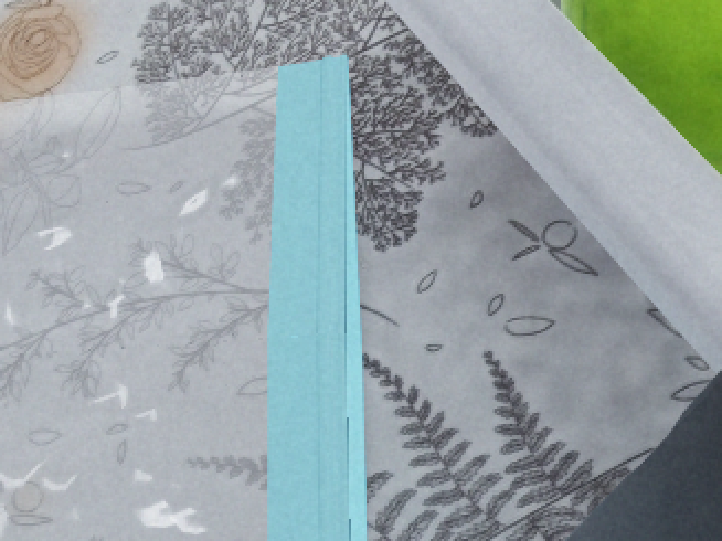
**Camera distance of point (639, 126)?**
10.6 cm.

**Say the depth of point (294, 29).**
24.4 cm.

**Next: depth of point (555, 316) minus depth of point (696, 248).**
11.1 cm.

**Which is closer: point (577, 460), point (283, 3)?**
Point (577, 460).

